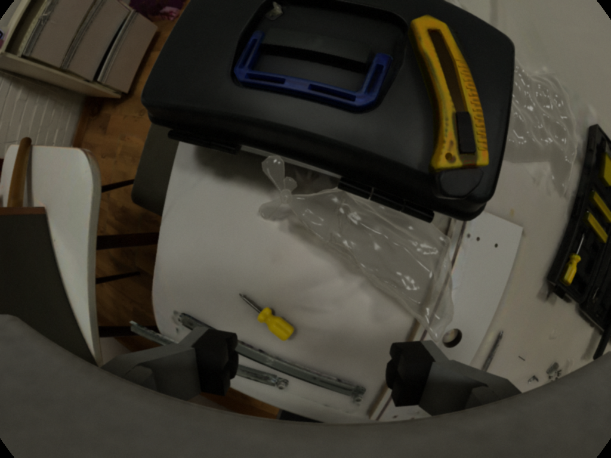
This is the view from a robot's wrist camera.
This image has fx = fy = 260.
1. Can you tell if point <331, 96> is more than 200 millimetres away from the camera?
No
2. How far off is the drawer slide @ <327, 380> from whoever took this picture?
31.9 centimetres
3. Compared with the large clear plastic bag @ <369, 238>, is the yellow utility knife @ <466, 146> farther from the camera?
No
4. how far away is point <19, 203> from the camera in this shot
27.9 centimetres
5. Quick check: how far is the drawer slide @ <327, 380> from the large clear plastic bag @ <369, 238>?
22.7 centimetres
